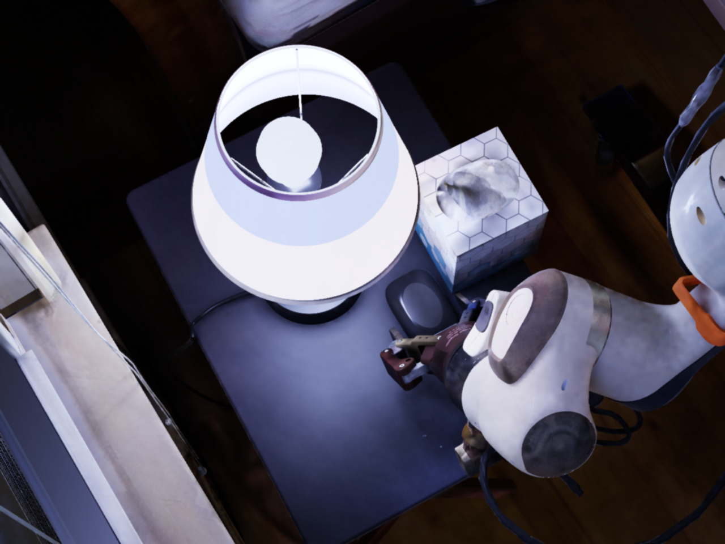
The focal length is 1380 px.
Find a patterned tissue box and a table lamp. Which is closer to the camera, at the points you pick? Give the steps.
Patterned tissue box: at (504, 217), depth ~ 145.2 cm
Table lamp: at (302, 255), depth ~ 123.6 cm
Depths: 123.6 < 145.2
Closer: table lamp
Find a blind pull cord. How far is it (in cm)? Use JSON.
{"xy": [168, 421], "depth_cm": 156.0}
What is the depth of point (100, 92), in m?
2.396
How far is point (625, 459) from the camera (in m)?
2.156
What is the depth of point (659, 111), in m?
2.354
